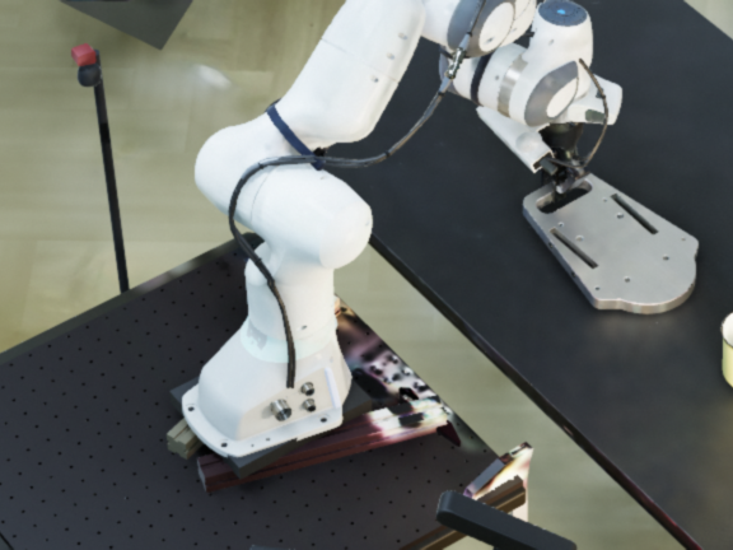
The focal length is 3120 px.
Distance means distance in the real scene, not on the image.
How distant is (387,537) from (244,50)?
217.2cm

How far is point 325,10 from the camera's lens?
605.0 centimetres

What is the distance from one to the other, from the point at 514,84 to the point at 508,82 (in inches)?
0.40

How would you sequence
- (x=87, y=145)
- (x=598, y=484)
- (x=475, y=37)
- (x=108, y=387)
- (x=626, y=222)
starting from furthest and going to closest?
1. (x=87, y=145)
2. (x=598, y=484)
3. (x=626, y=222)
4. (x=108, y=387)
5. (x=475, y=37)

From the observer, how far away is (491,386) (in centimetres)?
531.1

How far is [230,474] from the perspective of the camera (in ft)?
13.18

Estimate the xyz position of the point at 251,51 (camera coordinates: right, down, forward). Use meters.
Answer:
(-0.220, -0.427, 5.974)

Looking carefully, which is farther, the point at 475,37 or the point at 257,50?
the point at 257,50

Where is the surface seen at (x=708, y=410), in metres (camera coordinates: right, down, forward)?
(0.465, 0.184, 4.242)

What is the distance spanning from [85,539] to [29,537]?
7.2 cm

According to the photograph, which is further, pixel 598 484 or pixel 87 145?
pixel 87 145

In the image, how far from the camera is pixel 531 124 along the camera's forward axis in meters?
4.26

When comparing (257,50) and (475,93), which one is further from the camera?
(257,50)

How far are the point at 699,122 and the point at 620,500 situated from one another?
2.458ft

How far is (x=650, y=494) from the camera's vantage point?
4.14 m

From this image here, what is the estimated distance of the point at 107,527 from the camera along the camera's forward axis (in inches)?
157.17

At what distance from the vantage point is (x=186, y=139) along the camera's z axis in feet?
19.03

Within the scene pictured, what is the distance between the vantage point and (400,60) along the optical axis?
3.83 meters

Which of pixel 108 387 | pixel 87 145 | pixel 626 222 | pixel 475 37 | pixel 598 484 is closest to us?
pixel 475 37

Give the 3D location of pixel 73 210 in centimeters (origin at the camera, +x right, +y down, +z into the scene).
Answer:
(-53.2, -11.7, 567.0)

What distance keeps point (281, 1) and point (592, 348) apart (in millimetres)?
1913

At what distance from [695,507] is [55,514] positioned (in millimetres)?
840

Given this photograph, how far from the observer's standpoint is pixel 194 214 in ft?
18.54
